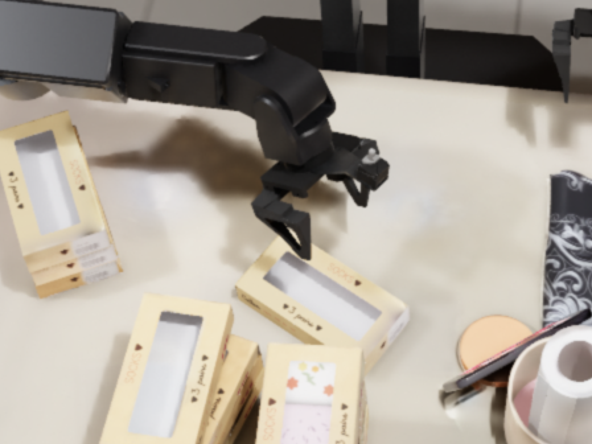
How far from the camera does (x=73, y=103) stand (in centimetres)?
193.6

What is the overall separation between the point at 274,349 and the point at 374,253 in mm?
295

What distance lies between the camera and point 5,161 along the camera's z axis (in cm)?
176.4

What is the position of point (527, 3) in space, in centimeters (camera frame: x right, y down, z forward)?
(46.3, -43.6, 296.6)

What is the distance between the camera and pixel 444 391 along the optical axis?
1.690m

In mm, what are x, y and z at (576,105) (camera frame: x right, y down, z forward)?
(356, -148, 1886)

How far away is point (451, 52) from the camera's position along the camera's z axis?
2.607 m

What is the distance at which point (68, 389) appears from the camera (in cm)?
172.3

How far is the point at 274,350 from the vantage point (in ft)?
5.035

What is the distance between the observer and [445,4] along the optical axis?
9.768 ft

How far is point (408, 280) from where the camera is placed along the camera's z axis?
1.768 meters

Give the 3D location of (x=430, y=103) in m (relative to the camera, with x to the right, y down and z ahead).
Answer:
(0.170, -0.150, 1.901)

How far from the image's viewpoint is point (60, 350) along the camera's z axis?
68.89 inches
